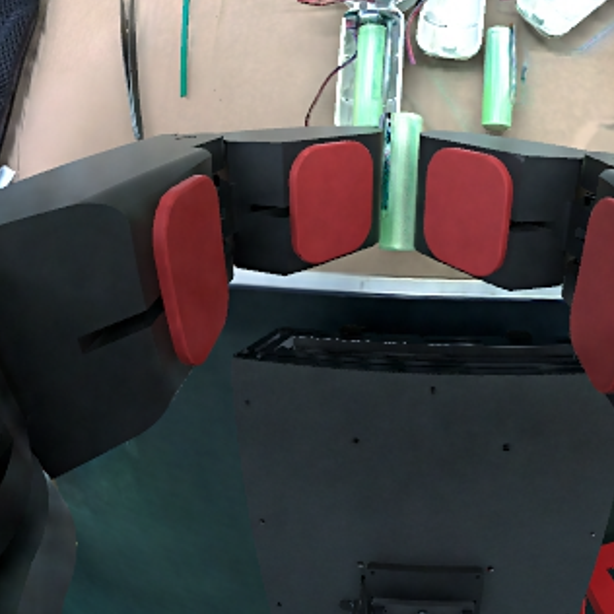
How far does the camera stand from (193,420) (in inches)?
43.68

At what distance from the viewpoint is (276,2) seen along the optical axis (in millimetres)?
195

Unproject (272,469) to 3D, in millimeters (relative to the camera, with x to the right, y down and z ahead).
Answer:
(-56, 223, 578)

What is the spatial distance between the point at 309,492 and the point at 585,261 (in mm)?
565

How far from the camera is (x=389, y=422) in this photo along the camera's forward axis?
51.5 centimetres

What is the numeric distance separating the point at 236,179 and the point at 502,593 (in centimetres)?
69.4

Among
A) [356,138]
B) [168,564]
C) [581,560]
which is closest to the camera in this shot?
[356,138]

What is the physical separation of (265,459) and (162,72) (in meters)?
0.492

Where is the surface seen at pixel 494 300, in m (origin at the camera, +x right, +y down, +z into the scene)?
(0.087, -0.002, 0.189)

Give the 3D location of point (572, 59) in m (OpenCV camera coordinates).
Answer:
(0.123, -0.118, 0.155)

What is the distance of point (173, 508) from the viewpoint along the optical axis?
3.963 ft

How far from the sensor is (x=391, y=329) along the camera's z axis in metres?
0.906

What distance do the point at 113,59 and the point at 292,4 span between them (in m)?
0.125

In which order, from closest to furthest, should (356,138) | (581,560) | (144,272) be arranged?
(144,272)
(356,138)
(581,560)

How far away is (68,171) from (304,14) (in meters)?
0.176

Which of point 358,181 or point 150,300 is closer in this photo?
point 150,300

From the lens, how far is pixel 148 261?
0.068 metres

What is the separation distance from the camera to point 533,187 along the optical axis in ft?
0.308

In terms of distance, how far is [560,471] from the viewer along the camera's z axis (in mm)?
464

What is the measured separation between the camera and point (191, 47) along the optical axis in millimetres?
214

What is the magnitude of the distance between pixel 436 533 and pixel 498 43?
1.903 feet

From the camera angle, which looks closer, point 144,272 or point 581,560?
point 144,272

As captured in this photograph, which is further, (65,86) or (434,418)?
(434,418)
